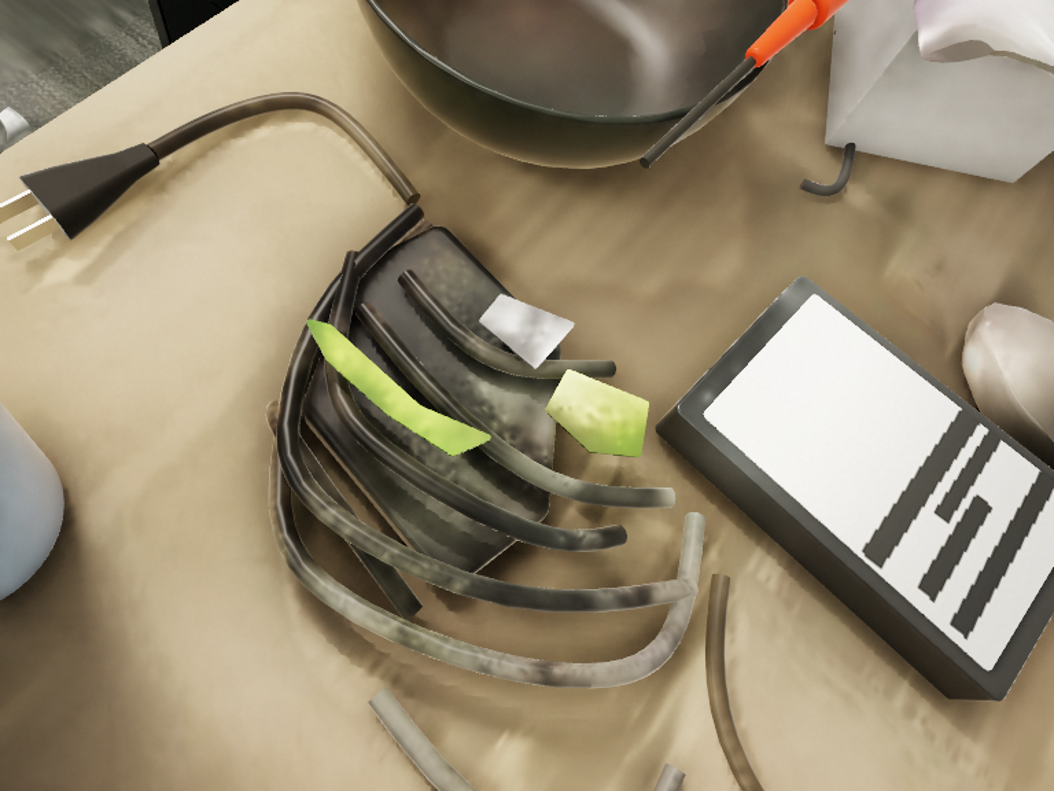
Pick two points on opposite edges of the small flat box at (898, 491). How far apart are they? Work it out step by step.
True span: about 13.8 cm
Opposite edges: (734, 341), (1045, 626)
Apparent span = sqrt((1045 - 734)^2 + (626 - 341)^2) = 422 px
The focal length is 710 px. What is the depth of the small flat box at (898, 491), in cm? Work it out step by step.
Distance from the camera = focal length * true span / apparent span = 710 * 13.8 / 422 = 23.2 cm
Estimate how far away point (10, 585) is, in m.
0.195
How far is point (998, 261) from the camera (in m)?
0.325
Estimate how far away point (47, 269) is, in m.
0.241
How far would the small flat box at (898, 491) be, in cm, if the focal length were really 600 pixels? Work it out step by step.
Distance from the camera = focal length * true span / apparent span = 600 * 13.8 / 422 = 19.6 cm
